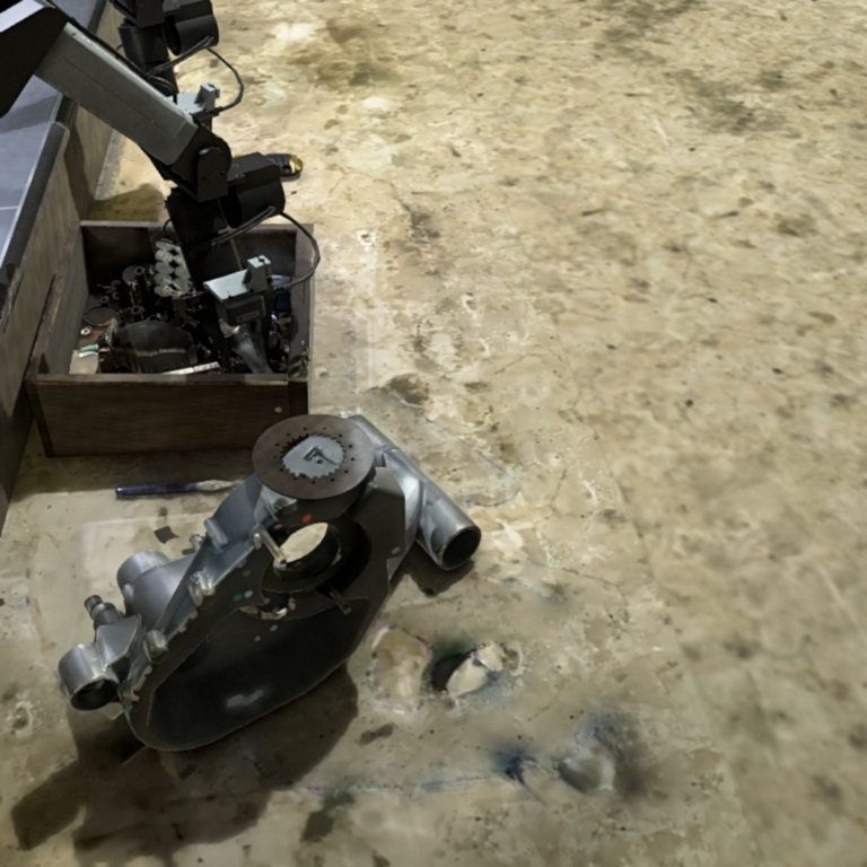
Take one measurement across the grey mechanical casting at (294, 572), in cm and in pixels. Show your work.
Real size ≈ 39.3 cm
Edges: (89, 711), (432, 480)
Apparent size = √((432 - 89)² + (711 - 480)²) = 414 px
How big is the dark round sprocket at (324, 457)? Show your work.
Real size ≈ 9.8 cm
Edges: (252, 457), (373, 457)
Apparent size = 373 - 252 = 121 px
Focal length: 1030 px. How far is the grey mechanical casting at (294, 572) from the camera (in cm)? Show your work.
Distance = focal length · real size / apparent size = 1030 · 39.3 / 414 = 97.8 cm
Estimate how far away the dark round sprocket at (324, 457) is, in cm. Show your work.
Distance = focal length · real size / apparent size = 1030 · 9.8 / 121 = 83.4 cm
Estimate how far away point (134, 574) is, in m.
0.94
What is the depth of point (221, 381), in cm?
110.2
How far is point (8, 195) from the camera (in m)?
1.23
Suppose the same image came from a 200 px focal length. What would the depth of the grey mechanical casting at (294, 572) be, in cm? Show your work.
Distance = focal length · real size / apparent size = 200 · 39.3 / 414 = 19.0 cm
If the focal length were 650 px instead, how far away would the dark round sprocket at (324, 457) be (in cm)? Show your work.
Distance = focal length · real size / apparent size = 650 · 9.8 / 121 = 52.6 cm
